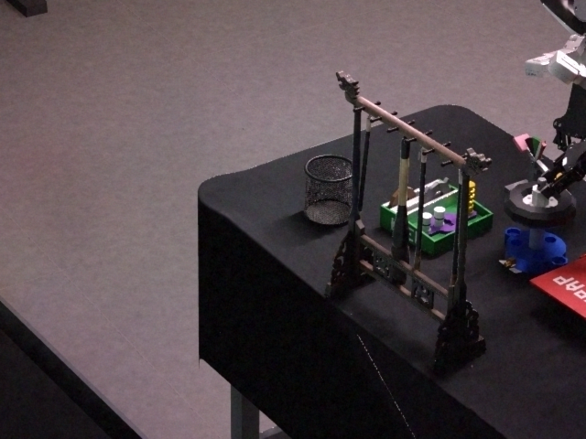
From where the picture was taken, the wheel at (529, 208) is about 3.14 m away.
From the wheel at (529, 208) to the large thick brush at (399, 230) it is 0.26 m.
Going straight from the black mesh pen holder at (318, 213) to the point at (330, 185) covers 0.11 m.
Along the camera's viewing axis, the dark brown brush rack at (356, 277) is 3.14 m out.
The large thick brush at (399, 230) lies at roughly 3.00 m from the camera.
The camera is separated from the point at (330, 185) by 3.43 m.
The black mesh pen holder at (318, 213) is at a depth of 3.33 m.
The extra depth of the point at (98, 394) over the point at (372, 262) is 0.84 m.
